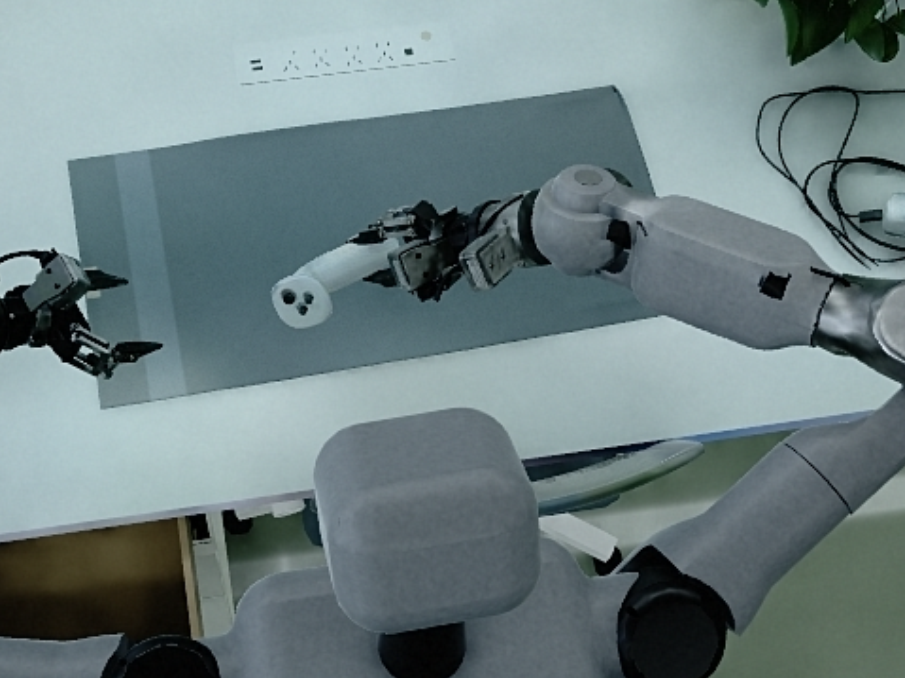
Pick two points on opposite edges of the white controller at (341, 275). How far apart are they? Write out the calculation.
Real size ≈ 14.8 cm
Endpoints: (279, 315), (396, 241)
Size in the image = √((396 - 279)² + (315 - 241)²) = 138 px
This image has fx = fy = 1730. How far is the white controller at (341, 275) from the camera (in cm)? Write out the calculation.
Depth = focal length · real size / size in the image = 1730 · 14.8 / 138 = 185.5 cm
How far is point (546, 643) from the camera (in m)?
1.440
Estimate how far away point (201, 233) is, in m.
2.140
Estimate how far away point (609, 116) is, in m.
2.246
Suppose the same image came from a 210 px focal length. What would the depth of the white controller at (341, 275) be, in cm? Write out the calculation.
Depth = focal length · real size / size in the image = 210 · 14.8 / 138 = 22.5 cm
